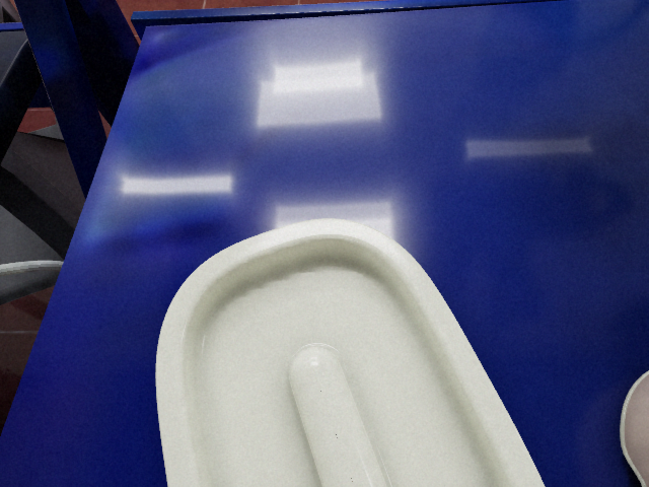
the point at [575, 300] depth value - 6.5 inches
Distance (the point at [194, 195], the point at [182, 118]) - 2.3 inches
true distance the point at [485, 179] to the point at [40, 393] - 8.7 inches
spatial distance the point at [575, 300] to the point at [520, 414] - 2.2 inches
